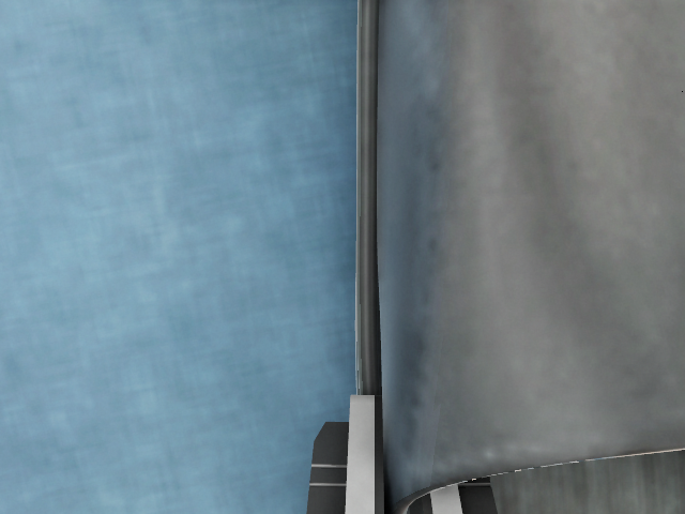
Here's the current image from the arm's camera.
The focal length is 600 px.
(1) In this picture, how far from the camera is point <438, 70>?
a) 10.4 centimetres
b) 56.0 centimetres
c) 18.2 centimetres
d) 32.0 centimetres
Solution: a) 10.4 centimetres
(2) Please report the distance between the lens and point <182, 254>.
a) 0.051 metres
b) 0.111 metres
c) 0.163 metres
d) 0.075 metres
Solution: c) 0.163 metres
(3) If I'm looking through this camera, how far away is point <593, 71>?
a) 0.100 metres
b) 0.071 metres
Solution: a) 0.100 metres
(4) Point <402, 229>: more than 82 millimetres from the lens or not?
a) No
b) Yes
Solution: b) Yes
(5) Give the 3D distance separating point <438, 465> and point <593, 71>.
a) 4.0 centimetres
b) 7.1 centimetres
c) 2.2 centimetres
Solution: b) 7.1 centimetres
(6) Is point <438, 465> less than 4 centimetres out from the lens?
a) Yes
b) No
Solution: b) No
